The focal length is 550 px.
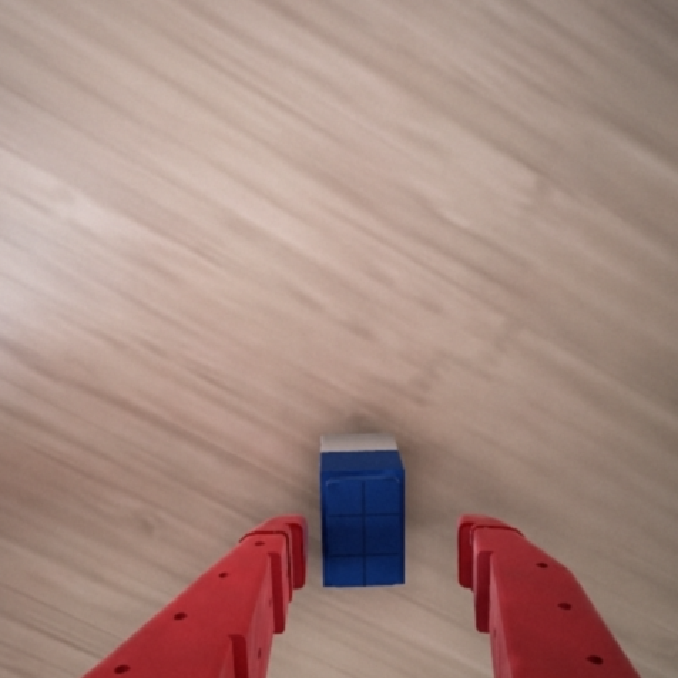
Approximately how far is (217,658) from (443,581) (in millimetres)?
79

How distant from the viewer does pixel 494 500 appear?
12.3 cm

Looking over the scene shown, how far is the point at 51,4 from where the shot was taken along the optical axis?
10.4cm

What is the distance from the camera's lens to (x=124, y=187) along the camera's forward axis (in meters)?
0.11

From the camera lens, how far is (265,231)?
0.367 feet

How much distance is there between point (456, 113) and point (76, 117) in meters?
0.07

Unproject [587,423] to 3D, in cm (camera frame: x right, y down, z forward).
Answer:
(5.5, 1.9, 12.0)

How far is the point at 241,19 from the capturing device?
105mm

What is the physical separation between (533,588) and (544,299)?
2.45 inches

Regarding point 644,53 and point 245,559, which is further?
point 644,53

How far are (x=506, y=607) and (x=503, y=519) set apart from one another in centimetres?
5.8

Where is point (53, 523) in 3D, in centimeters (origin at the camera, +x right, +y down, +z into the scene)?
(-6.3, 4.1, 12.2)

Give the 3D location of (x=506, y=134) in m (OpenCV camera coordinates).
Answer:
(0.034, -0.041, 0.109)

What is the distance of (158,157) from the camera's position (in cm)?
10.9

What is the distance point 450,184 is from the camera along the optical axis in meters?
0.11

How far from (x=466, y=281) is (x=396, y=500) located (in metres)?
0.05

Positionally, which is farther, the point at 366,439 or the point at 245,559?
the point at 366,439

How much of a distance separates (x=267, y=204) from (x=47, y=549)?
91 millimetres

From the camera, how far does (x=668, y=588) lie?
12.8 centimetres

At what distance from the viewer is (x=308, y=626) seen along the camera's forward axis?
12.8 centimetres
